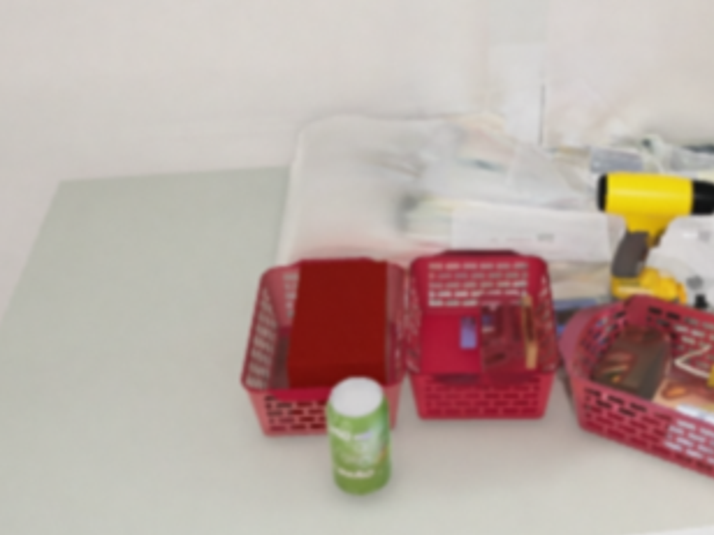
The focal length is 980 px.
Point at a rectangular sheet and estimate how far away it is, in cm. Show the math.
Pixel: (474, 218)
Endpoints: (452, 225), (609, 239)
Span in pixels = √((609 − 452)² + (239 − 225)²) = 158 px
Physical span ≈ 21.9 cm
Depth = focal length × physical span / span in pixels = 980 × 21.9 / 158 = 135.8 cm
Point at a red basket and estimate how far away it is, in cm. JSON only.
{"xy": [638, 431], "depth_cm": 109.3}
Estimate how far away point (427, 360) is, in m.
1.24
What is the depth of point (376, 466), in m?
1.03
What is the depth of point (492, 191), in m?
1.46
